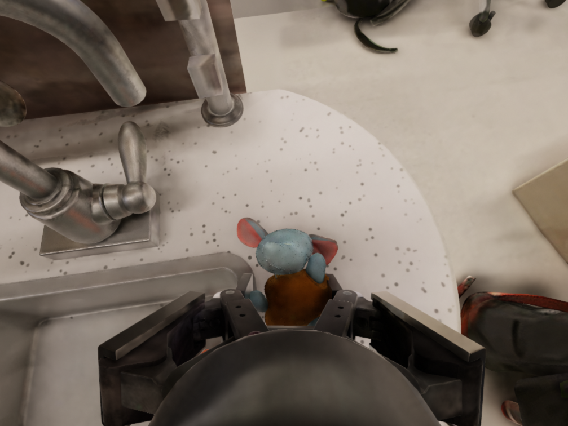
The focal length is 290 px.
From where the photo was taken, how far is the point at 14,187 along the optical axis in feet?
0.561

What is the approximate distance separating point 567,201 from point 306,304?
899 mm

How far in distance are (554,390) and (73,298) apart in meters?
0.762

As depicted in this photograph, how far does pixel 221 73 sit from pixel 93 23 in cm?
14.2

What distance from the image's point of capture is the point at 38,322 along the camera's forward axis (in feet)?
0.954

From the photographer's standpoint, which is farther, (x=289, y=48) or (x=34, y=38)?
(x=289, y=48)

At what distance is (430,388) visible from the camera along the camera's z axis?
9.5cm

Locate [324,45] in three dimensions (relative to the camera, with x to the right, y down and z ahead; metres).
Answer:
(0.160, -0.660, 1.128)

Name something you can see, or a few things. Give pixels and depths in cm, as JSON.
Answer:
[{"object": "tap lever", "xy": [142, 194], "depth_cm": 21.5}, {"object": "metal faucet", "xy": [76, 16], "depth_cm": 11.6}]

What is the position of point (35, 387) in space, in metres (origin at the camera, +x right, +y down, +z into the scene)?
(-0.235, 0.165, 0.271)

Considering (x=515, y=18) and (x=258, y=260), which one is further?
(x=515, y=18)

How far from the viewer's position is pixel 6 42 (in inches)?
9.10

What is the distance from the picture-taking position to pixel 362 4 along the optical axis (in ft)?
3.453

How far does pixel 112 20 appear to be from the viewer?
22.7cm

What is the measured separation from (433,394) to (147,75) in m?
0.322

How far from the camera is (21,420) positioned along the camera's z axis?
260mm

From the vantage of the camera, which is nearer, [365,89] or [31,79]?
[31,79]

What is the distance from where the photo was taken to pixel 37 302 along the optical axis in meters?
0.250
